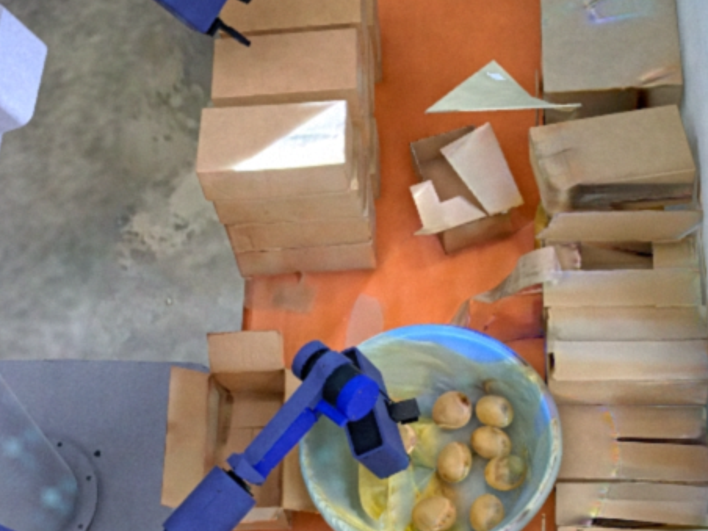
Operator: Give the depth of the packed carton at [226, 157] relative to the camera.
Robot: Its depth is about 202 cm.
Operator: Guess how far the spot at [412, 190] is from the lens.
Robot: The spot at [412, 190] sits about 222 cm away.
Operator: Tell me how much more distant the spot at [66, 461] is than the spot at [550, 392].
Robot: Depth difference is 56 cm.
